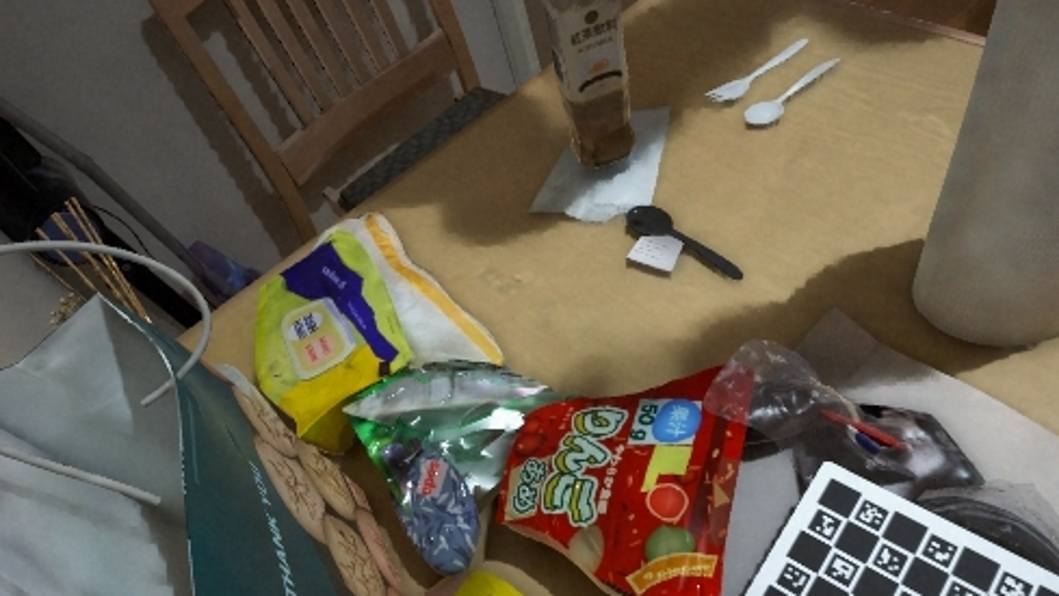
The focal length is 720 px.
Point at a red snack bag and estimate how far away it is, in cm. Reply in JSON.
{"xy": [631, 484], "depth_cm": 46.9}
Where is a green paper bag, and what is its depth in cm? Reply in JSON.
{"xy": [74, 586], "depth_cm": 37.2}
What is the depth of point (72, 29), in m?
1.12
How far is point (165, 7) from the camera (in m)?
1.12
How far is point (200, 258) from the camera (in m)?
1.33
